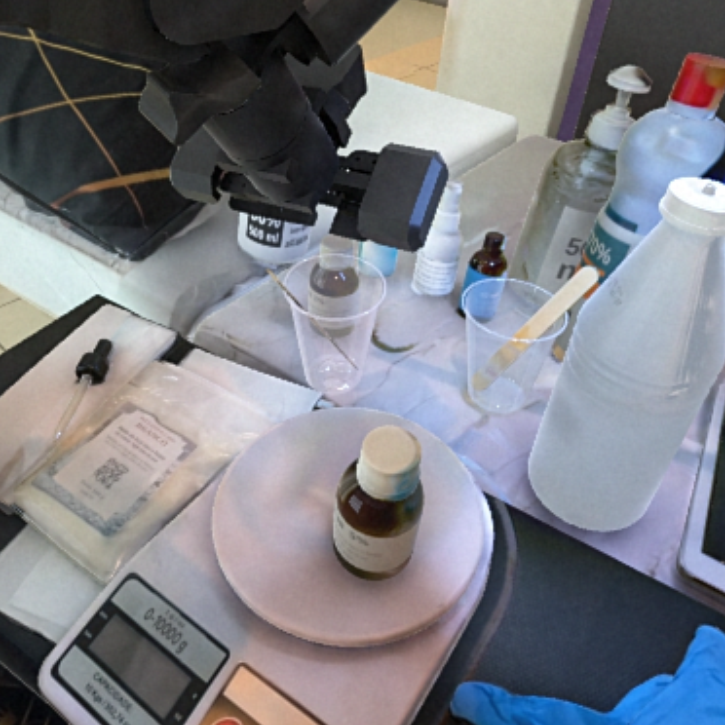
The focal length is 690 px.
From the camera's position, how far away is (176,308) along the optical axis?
0.621 meters

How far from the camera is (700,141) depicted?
0.450 meters

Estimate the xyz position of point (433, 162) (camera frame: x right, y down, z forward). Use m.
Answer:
(0.043, -0.122, 0.413)

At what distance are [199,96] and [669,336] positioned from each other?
10.29 inches

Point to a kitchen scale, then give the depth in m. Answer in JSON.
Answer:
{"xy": [271, 642], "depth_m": 0.342}

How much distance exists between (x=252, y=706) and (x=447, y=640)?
97 millimetres

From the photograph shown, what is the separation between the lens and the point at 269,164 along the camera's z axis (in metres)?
0.384

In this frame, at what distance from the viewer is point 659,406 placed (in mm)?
375

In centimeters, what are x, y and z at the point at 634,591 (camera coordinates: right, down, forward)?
(15.0, 12.6, 39.7)

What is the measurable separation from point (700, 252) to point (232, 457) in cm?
28.7

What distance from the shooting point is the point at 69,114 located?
65.3cm

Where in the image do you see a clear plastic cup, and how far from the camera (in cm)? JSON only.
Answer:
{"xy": [503, 308], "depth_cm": 53.1}

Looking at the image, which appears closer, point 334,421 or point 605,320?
point 605,320

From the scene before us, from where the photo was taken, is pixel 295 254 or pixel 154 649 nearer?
pixel 154 649

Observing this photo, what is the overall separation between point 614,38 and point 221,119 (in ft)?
4.221

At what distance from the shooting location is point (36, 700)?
0.399 m

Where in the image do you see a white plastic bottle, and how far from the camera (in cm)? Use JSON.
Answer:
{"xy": [648, 375], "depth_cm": 36.3}

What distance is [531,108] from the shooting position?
2.115 metres

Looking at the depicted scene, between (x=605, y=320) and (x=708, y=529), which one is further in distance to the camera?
(x=708, y=529)

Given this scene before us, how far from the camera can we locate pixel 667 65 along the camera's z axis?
1.333 m
